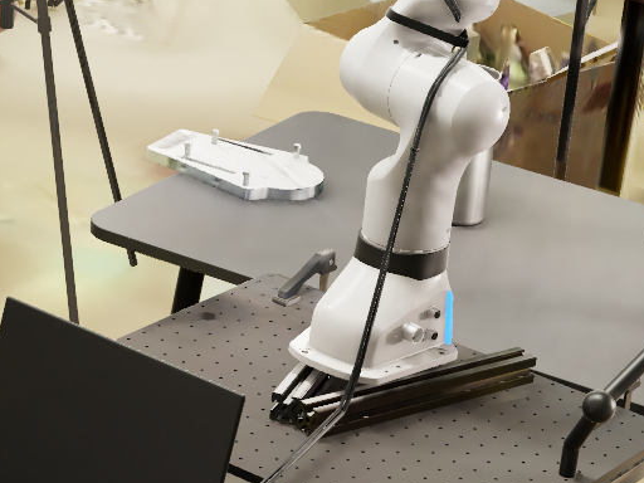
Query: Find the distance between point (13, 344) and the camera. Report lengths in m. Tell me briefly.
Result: Close to 2.97 metres.
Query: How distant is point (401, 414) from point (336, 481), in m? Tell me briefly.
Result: Roughly 0.20 metres.
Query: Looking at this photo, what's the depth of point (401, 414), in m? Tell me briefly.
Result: Around 3.29 metres.
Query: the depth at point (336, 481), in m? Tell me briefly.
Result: It's roughly 3.13 metres from the lens.
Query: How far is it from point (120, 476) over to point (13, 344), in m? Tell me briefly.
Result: Estimated: 0.21 metres.
